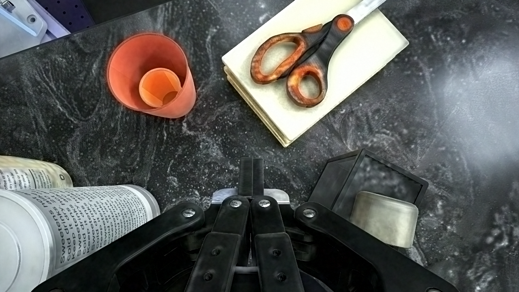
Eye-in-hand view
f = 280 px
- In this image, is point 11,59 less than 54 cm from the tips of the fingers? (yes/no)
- yes
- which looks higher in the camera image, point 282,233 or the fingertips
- the fingertips
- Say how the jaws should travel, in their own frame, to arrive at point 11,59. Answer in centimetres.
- 30.0 cm to the left; 2.5 cm up; 21.9 cm forward
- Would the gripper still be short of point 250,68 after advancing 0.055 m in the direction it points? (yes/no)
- yes
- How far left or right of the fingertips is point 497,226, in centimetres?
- 27.4 cm to the right
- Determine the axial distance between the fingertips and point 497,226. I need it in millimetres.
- 105 mm
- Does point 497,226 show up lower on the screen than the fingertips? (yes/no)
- yes
